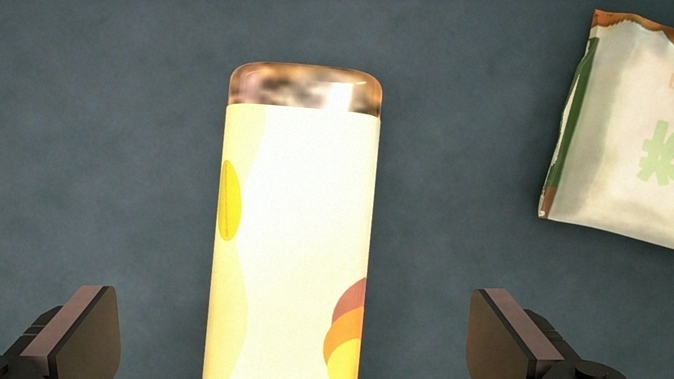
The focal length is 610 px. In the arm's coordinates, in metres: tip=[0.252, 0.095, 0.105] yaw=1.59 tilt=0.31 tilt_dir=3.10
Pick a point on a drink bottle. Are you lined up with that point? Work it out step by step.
Drink bottle: at (291, 360)
Where the gripper would land: (291, 290)
Gap right in the picture ≈ 0.001 m
Gap up in the picture ≈ -0.024 m
Picture right, in the arm's axes = (cos(yaw), sin(yaw)) = (cos(1.59), sin(1.59)) = (-0.019, 1.000)
Picture up, in the arm's axes = (-sin(yaw), cos(yaw)) = (-1.000, -0.019)
Move = gap right × picture right + gap up × picture up = 0.001 × (-0.019, 1.000) + (-0.024) × (-1.000, -0.019) = (0.024, 0.001) m
Goal = tip + move = (0.252, 0.095) + (0.024, 0.001) = (0.276, 0.096) m
Distance to move = √(0.024² + 0.001²) = 0.024 m
Lined up (within 0.02 m)? 0.024 ≥ 0.02, so no
